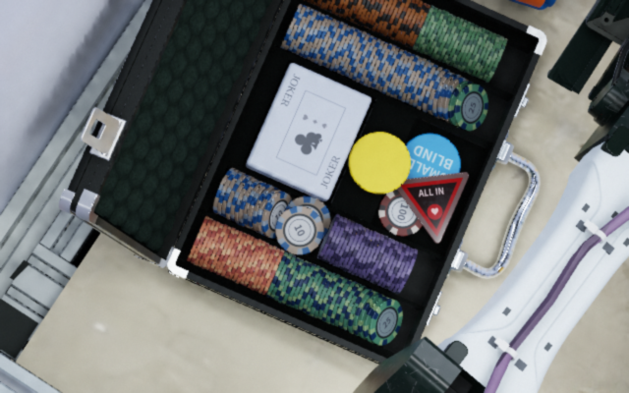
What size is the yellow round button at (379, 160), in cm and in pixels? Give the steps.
Actual size ≈ 5.1 cm
Endpoints: (379, 131), (379, 194)
Size in pixels = 194 − 131 = 63 px
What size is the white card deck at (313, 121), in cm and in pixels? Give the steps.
Actual size ≈ 9.2 cm
Endpoints: (286, 184), (332, 79)
Size in pixels = √((332 − 286)² + (184 − 79)²) = 115 px
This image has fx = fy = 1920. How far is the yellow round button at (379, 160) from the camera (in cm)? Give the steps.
Depth = focal length × actual size / size in pixels = 1920 × 5.1 / 63 = 155.4 cm
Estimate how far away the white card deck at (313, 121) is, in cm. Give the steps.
Depth = focal length × actual size / size in pixels = 1920 × 9.2 / 115 = 153.6 cm
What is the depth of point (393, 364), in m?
1.167
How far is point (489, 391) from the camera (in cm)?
112.6
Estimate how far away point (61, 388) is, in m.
1.531
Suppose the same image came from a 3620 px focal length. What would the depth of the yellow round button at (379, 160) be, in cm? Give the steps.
Depth = focal length × actual size / size in pixels = 3620 × 5.1 / 63 = 293.0 cm
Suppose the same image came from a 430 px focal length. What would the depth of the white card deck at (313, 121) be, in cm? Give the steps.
Depth = focal length × actual size / size in pixels = 430 × 9.2 / 115 = 34.4 cm
